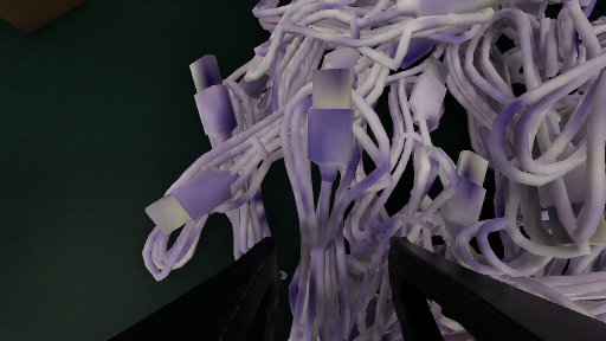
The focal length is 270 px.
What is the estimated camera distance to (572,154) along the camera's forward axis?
0.247 ft

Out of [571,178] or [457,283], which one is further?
[571,178]

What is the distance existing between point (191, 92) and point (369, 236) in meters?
0.112

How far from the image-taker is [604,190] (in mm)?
67

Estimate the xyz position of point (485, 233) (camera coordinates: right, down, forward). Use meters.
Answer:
(0.059, 0.020, 0.088)

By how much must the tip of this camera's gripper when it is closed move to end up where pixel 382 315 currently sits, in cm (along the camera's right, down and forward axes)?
(1.8, 2.3, 0.4)

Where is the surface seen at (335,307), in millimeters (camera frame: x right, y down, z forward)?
(12, 50, 100)

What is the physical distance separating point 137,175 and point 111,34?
0.078 m

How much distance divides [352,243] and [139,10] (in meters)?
0.164

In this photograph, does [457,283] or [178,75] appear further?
[178,75]

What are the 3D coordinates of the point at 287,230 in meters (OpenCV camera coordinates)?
(-0.008, 0.029, 0.132)

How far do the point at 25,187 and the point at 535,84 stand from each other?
0.734 ft

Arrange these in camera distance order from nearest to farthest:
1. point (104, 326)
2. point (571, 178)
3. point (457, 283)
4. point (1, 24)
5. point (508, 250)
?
point (457, 283) < point (571, 178) < point (508, 250) < point (104, 326) < point (1, 24)

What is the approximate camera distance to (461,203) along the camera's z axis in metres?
0.097

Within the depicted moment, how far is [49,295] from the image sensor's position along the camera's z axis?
0.127 metres

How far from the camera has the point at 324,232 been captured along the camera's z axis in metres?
0.090

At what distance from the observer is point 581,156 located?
7.4 centimetres

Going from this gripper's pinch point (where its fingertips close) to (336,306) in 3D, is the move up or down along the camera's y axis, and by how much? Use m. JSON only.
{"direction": "down", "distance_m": 0.022}

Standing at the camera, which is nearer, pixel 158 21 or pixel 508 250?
pixel 508 250

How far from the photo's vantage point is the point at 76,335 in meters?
0.125

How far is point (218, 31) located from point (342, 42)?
0.269ft

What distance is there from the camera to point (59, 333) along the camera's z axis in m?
0.125

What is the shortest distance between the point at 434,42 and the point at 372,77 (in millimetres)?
57

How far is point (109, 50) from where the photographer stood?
5.68 inches

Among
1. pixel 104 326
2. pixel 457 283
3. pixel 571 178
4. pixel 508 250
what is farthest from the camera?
pixel 104 326

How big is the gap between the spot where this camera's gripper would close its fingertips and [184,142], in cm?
9.3

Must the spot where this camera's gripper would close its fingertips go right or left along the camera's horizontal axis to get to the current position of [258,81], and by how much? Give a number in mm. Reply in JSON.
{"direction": "left", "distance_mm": 29}
